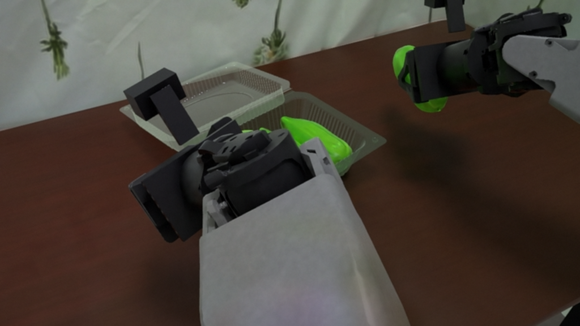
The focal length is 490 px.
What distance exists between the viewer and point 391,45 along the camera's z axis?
95.8 cm

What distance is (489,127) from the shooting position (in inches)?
30.29

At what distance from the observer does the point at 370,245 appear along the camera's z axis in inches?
11.31

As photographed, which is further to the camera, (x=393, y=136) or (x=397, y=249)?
(x=393, y=136)

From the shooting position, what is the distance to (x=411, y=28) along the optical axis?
1011 mm

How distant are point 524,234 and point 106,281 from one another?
50.4 centimetres

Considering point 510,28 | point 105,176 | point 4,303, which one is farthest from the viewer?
point 105,176

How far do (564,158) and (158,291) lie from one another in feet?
1.929

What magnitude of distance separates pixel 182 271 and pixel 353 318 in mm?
392

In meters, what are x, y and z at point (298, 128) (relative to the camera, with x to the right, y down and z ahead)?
(0.012, -0.048, 0.696)

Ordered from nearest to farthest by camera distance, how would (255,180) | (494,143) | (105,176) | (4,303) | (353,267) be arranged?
(353,267) < (255,180) < (4,303) < (105,176) < (494,143)

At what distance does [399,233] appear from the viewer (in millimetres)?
613

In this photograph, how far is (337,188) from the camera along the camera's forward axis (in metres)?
0.279

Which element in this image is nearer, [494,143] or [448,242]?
[448,242]

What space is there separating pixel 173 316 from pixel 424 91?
38.6 cm

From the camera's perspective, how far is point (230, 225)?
28.9cm

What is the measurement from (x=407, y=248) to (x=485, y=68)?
0.226 meters

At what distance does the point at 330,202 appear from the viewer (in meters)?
0.262

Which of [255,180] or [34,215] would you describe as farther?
[34,215]

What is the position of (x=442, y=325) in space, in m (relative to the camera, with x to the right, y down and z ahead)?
(0.160, 0.172, 0.521)

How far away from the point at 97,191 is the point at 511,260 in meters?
0.535

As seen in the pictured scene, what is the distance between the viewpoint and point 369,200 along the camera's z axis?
65.5 centimetres

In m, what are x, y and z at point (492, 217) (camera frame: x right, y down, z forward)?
(0.259, 0.070, 0.632)
